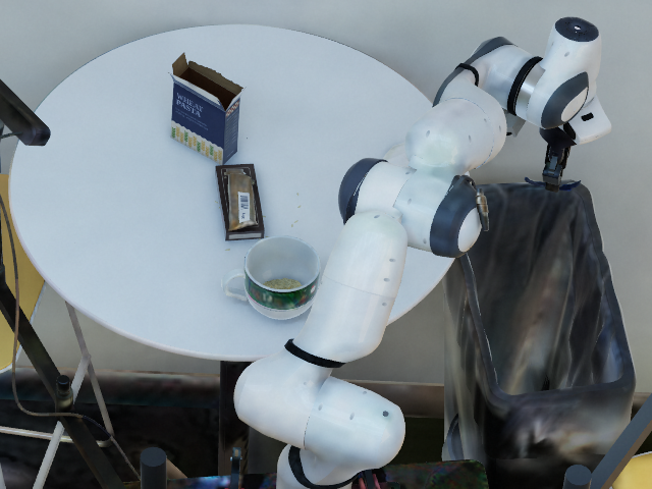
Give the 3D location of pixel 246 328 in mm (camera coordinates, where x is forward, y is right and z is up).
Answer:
(4427, -126, -132)

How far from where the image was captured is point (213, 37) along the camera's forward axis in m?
4.878

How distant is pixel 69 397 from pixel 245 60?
1.187 meters

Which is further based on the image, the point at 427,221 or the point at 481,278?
the point at 481,278

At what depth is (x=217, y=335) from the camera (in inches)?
173.79

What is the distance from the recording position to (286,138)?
4719mm

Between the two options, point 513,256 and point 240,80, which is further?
point 513,256

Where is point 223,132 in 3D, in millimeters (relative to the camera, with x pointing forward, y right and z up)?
(4611, -167, 182)

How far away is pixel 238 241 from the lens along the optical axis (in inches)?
179.24

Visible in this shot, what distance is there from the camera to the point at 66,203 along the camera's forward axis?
4.593 meters

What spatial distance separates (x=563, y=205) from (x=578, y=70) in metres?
0.785

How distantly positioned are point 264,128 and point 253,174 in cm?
13.0

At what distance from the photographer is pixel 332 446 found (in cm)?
399.5

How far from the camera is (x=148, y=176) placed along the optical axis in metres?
4.642

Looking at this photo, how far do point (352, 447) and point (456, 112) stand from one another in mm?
512

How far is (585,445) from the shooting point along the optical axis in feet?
15.926

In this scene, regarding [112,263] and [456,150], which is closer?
[456,150]
